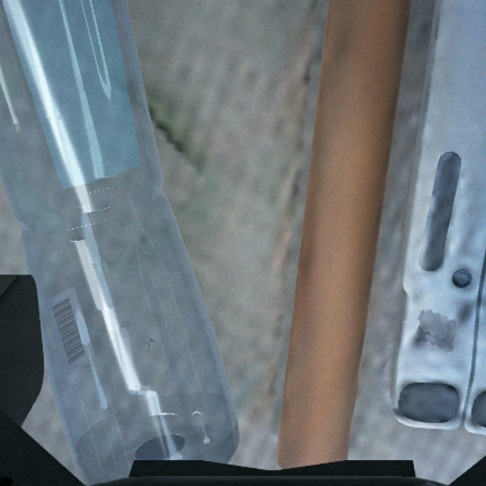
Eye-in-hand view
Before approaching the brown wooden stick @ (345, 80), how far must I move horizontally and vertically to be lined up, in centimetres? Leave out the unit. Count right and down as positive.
+1.6, -1.4
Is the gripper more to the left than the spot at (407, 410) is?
Yes.
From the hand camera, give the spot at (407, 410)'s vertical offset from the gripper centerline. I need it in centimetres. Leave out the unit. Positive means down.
+11.7
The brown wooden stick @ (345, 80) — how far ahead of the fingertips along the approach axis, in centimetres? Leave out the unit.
16.7
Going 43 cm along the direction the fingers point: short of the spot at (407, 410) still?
No.
